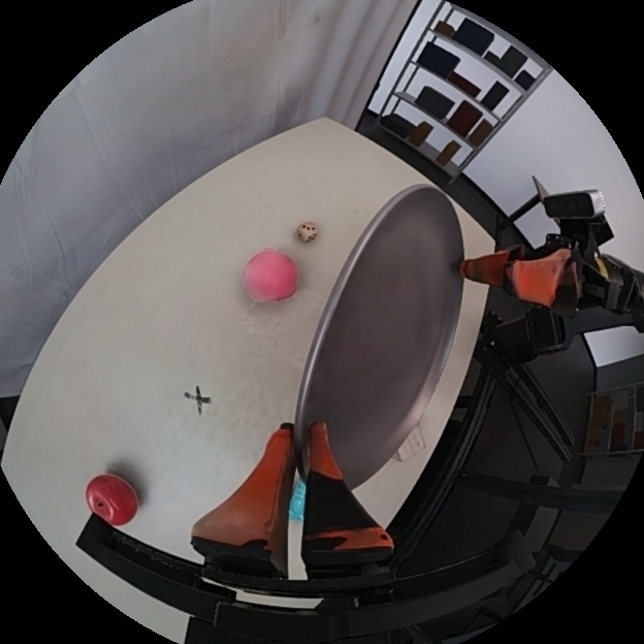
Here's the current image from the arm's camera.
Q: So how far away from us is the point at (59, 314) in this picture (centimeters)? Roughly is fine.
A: 29 centimeters
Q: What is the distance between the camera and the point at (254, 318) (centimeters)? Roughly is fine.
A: 35 centimeters
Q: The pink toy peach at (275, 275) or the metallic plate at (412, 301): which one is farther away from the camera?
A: the pink toy peach
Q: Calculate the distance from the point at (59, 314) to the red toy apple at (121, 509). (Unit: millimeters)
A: 421 millimeters
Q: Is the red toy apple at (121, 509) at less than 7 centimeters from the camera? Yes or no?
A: no
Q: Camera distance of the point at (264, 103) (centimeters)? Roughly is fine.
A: 44 centimeters
